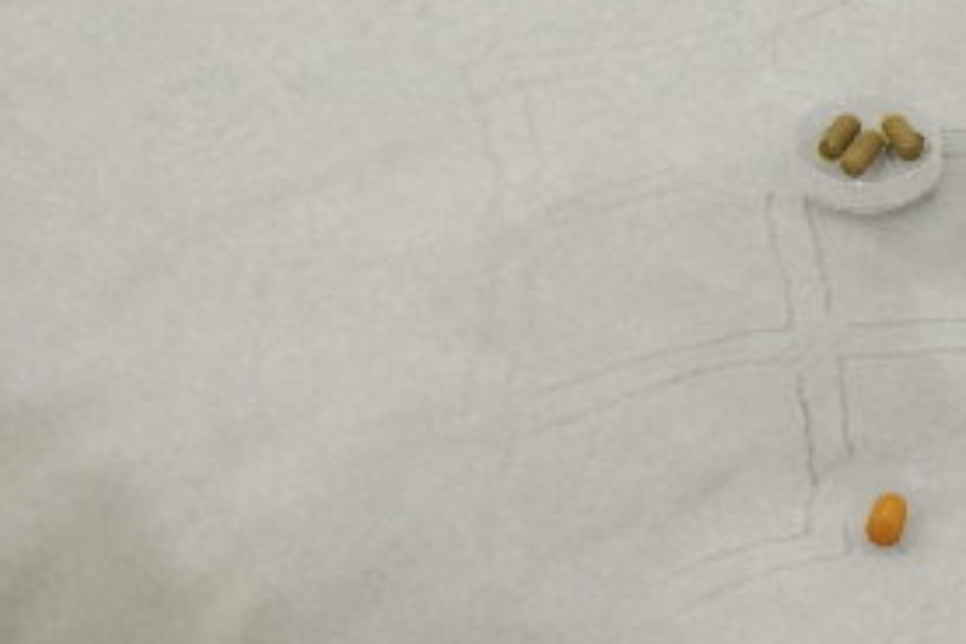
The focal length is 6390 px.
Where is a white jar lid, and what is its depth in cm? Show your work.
Location: (887, 183)
Edges: (791, 152), (940, 152)
Span in the image = 940 - 791 = 149 px
Physical span ~ 6.5 cm
Depth = focal length * physical span / span in the image = 6390 * 6.5 / 149 = 278.8 cm
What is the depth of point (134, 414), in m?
2.728
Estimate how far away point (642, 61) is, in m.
2.870
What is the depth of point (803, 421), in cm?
267.0
